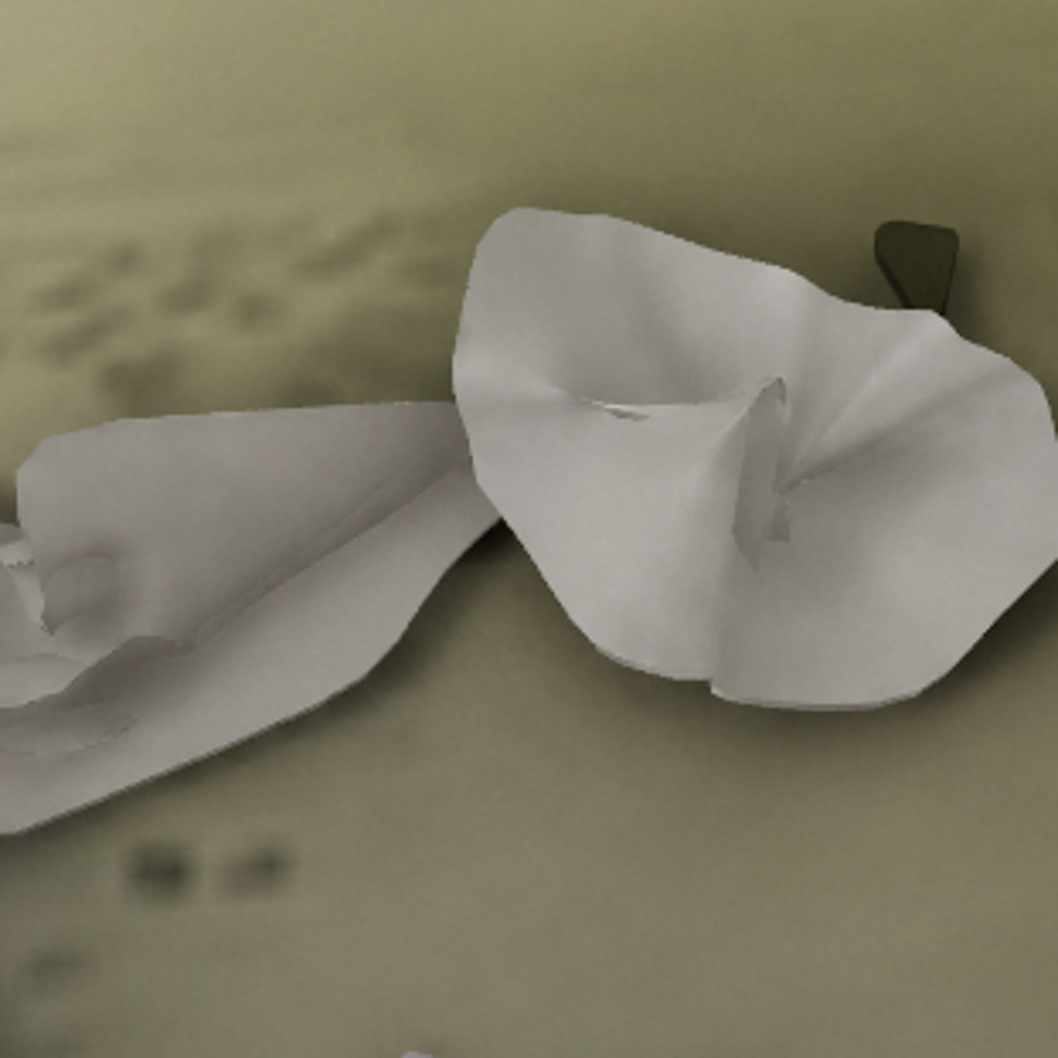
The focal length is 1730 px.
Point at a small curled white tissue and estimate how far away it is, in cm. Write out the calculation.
Location: (124, 685)
Endpoints: (67, 432), (142, 781)
Size in pixels = sqrt((142 - 67)^2 + (781 - 432)^2) = 357 px
Physical size ≈ 3.2 cm
Depth = focal length * physical size / size in pixels = 1730 * 3.2 / 357 = 15.5 cm
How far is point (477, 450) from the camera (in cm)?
15.3
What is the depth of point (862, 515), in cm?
15.8
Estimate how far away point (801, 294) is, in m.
0.17
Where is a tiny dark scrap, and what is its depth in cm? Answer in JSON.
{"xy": [906, 253], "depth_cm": 17.6}
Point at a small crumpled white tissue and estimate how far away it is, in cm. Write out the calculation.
Location: (773, 563)
Endpoints: (456, 394), (1044, 569)
Size in pixels = sqrt((1044 - 456)^2 + (569 - 394)^2) = 613 px
Physical size ≈ 5.3 cm
Depth = focal length * physical size / size in pixels = 1730 * 5.3 / 613 = 15.0 cm
